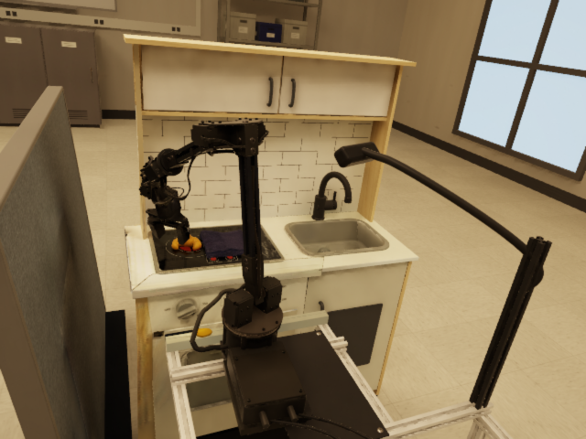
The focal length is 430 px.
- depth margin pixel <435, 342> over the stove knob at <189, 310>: 96.5 cm
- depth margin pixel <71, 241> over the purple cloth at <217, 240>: 17.2 cm
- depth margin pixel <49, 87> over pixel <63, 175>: 18.4 cm
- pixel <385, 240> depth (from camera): 108.4 cm
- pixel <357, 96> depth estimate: 103.0 cm
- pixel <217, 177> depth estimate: 105.5 cm
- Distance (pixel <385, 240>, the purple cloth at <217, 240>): 41.9 cm
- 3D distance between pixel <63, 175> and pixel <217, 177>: 44.4 cm
